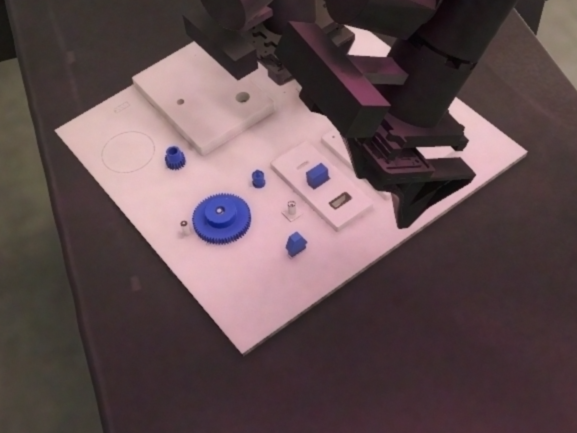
Question: Would you mind estimating how wide the large blue gear located at 229,222 is? A rough figure will do.
Answer: 6 cm.

Question: What depth would a depth sensor at the camera report for the large blue gear located at 229,222? A rough figure will do.
Answer: 84 cm.

